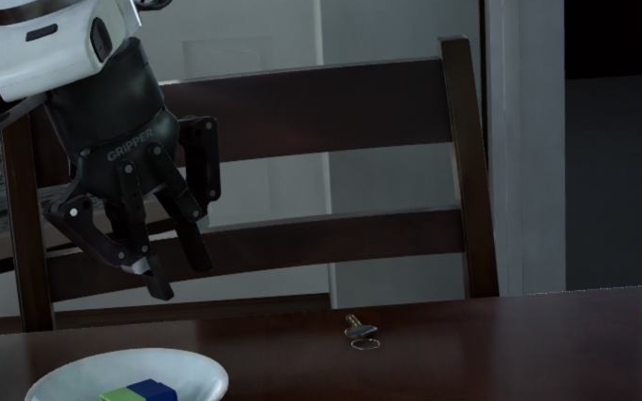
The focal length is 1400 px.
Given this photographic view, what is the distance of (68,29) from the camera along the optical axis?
84.4cm

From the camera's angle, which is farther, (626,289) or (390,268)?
(390,268)

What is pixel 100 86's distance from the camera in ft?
2.918

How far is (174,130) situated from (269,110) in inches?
10.46

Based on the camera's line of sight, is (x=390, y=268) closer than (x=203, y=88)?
No

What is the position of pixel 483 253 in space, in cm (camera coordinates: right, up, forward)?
(13.9, -4.6, 120.2)

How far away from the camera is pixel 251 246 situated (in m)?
1.211

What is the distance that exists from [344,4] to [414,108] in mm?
1508

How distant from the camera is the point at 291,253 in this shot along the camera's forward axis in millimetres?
1214

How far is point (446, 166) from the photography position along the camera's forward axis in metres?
2.791

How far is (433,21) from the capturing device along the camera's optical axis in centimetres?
270.5

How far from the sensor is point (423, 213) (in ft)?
3.971

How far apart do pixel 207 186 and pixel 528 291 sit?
6.510 feet

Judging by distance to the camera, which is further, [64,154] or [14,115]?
[64,154]

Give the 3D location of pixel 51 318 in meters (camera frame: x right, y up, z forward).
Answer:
(-0.225, -0.098, 1.172)

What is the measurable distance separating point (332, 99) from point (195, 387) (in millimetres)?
336

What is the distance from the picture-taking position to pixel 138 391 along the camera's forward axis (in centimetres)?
93.6
